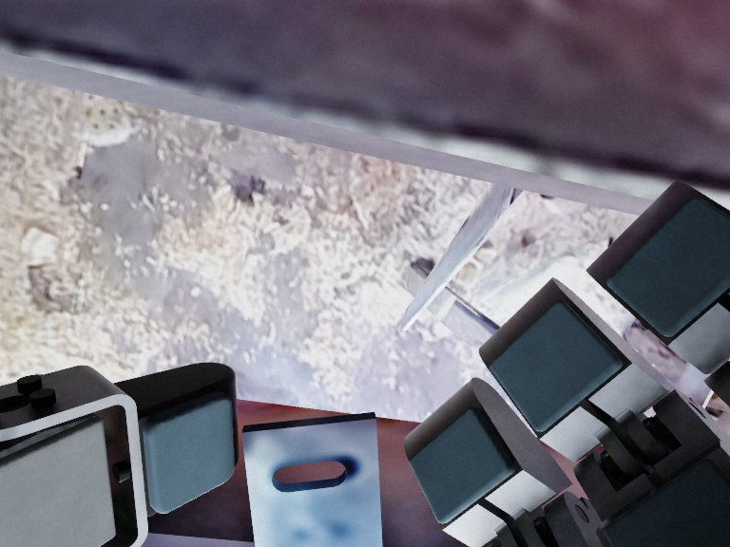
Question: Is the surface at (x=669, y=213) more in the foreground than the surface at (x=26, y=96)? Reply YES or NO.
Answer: YES

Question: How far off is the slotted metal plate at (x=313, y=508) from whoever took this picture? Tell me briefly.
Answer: Looks like 0.109 metres.

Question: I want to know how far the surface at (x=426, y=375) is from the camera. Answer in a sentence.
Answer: Its depth is about 0.986 metres.

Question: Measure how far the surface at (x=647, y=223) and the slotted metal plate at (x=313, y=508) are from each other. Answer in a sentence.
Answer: My estimate is 0.094 metres.

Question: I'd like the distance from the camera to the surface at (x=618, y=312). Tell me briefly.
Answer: About 1.000 metres.

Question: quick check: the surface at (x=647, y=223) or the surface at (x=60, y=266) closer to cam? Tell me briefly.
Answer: The surface at (x=647, y=223), I think.

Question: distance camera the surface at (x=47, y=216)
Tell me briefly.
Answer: Depth: 0.852 metres.

